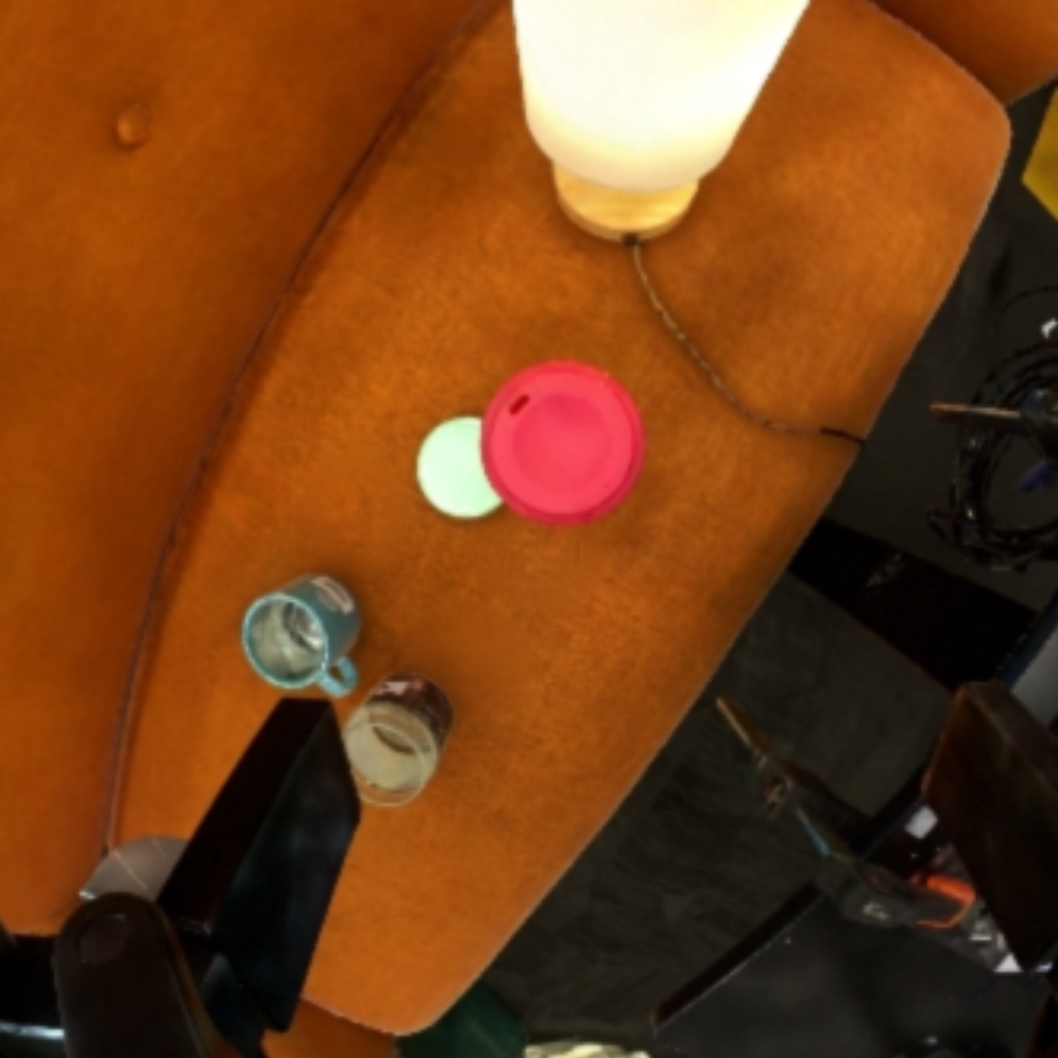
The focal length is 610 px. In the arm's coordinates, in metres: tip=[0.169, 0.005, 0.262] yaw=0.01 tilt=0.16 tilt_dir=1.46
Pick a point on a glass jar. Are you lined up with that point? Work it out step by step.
Glass jar: pixel (396, 728)
Going straight down, the gripper lands at: (586, 500)
Offset right in the image ≈ -0.143 m
Offset up in the image ≈ -0.181 m
Image right, in the arm's axes = (cos(yaw), sin(yaw)) = (cos(0.01), sin(0.01)) = (1.000, 0.010)
Image up, in the arm's axes = (-sin(yaw), cos(yaw)) = (-0.010, 1.000)
Move = offset right × image right + offset up × image up = -0.143 × (1.000, 0.010) + (-0.181) × (-0.010, 1.000) = (-0.141, -0.182) m
Goal = tip + move = (0.169, 0.005) + (-0.141, -0.182) = (0.028, -0.177) m
Length of the move = √((-0.141)² + (-0.182)²) = 0.230 m
Lined up (within 0.02 m)? 0.230 ≥ 0.02, so no
